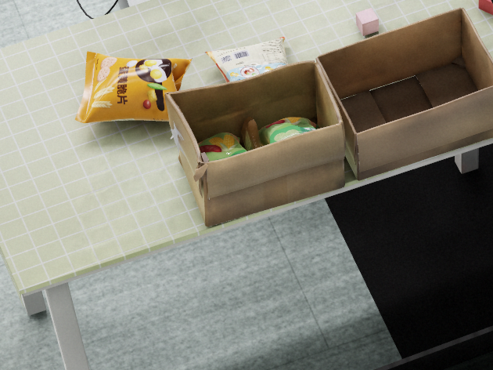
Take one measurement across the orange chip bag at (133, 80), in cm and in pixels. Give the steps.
Real size ≈ 11.9 cm
Edges: (131, 119), (135, 58)
Size in pixels = √((135 - 131)² + (119 - 58)²) = 61 px
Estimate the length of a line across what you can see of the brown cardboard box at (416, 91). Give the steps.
Real size ≈ 25.4 cm
Edges: (396, 28), (437, 155)
Size in pixels = √((437 - 396)² + (155 - 28)²) = 133 px
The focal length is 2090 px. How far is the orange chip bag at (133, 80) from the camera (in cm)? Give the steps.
Depth = focal length × real size / size in pixels = 2090 × 11.9 / 61 = 407.7 cm
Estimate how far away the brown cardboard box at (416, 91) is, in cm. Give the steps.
Depth = focal length × real size / size in pixels = 2090 × 25.4 / 133 = 399.1 cm
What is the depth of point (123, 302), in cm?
468.1
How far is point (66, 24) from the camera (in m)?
5.20
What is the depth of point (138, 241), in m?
3.88
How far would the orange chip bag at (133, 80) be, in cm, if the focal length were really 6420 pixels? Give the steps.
Depth = focal length × real size / size in pixels = 6420 × 11.9 / 61 = 1252.4 cm
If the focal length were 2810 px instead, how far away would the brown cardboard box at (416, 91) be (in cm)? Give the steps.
Depth = focal length × real size / size in pixels = 2810 × 25.4 / 133 = 536.6 cm
